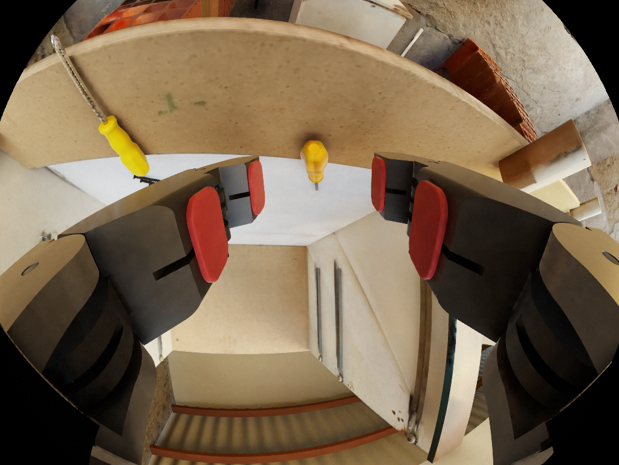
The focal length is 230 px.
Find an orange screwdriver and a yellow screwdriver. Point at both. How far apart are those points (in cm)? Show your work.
Orange screwdriver: at (315, 157), depth ≈ 17.5 cm
Yellow screwdriver: at (117, 143), depth ≈ 13.3 cm
Difference in the image plane ≈ 16.9 cm
Depth difference = 17.5 − 13.3 = 4.2 cm
Distance = √(difference in the image plane² + depth difference²) = √(16.9² + 4.2²) = 17.4 cm
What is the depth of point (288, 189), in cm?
37.1
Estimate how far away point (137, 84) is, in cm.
10.0
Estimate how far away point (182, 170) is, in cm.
27.7
